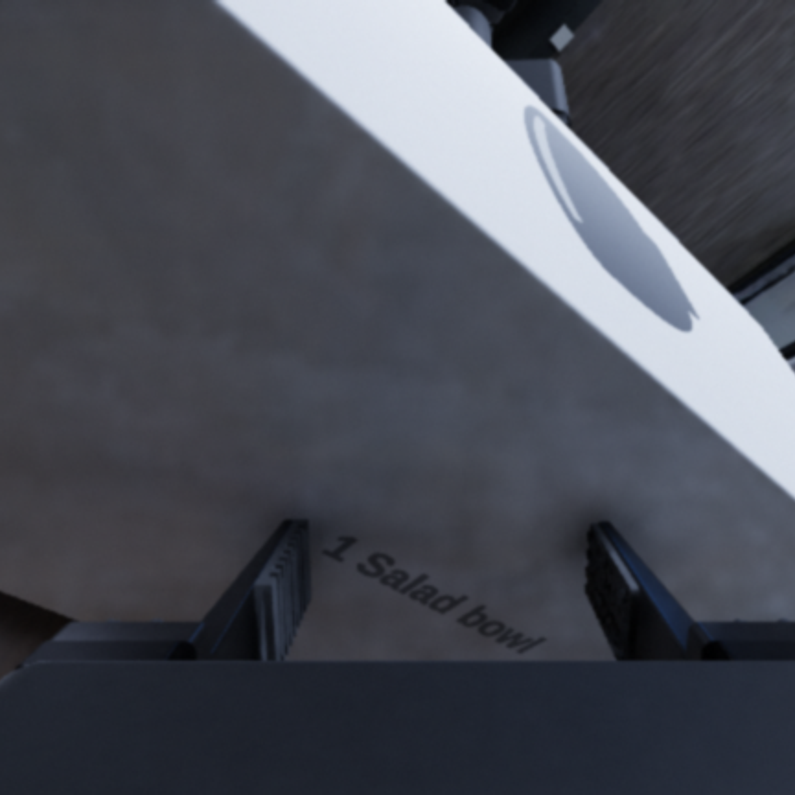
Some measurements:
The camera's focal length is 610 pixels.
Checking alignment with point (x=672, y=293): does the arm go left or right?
right
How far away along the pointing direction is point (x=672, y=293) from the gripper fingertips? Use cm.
7.5
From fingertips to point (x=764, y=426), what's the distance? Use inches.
4.4
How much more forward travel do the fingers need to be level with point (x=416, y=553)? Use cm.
0.8
